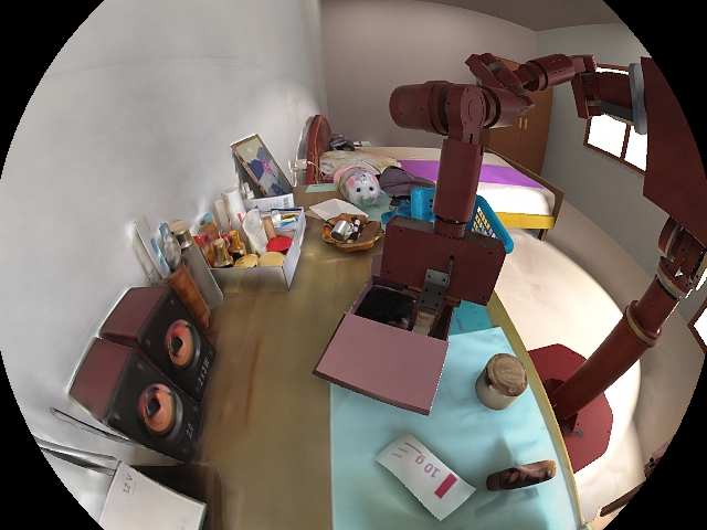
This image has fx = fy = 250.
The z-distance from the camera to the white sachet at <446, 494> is seventeen centimetres.
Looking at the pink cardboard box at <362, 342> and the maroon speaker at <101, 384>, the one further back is the pink cardboard box.
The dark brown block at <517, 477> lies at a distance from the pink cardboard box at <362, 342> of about twenty-five centimetres.
